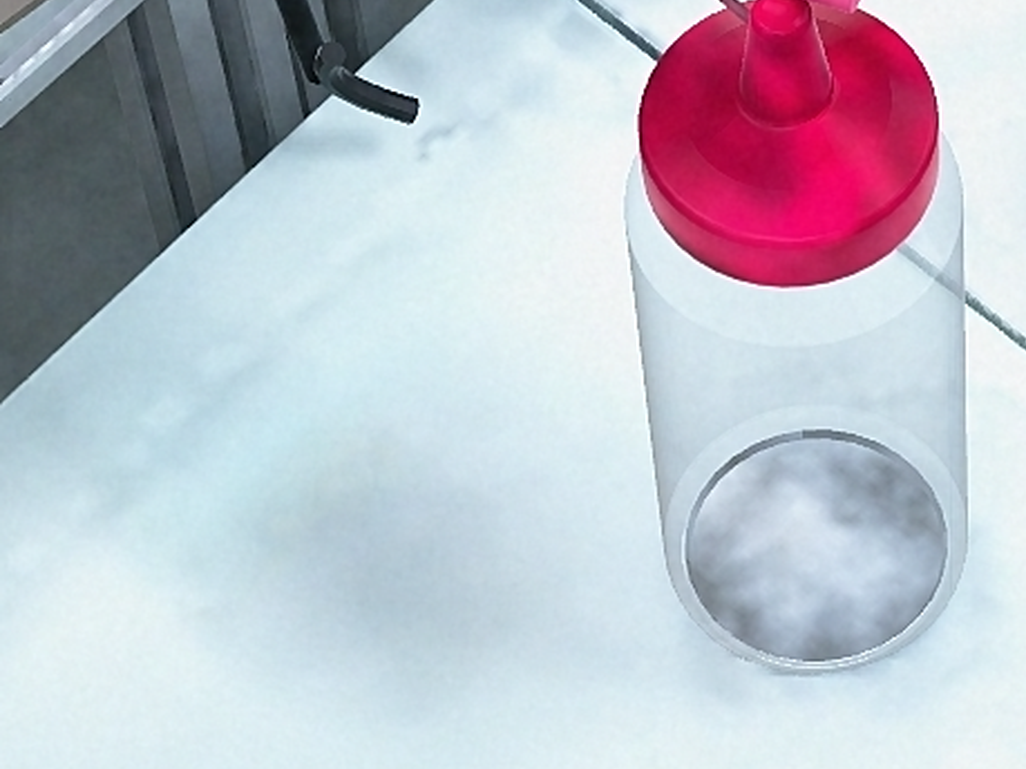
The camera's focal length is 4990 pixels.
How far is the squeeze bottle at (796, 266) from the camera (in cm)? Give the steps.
Real size ≈ 6.1 cm
Edge pixels: (630, 269), (962, 265)
Apparent size = √((962 - 630)² + (269 - 265)²) = 332 px
Distance = focal length × real size / apparent size = 4990 × 6.1 / 332 = 91.7 cm
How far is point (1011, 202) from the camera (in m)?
1.081
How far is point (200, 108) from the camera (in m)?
1.121
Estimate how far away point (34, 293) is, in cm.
182.4
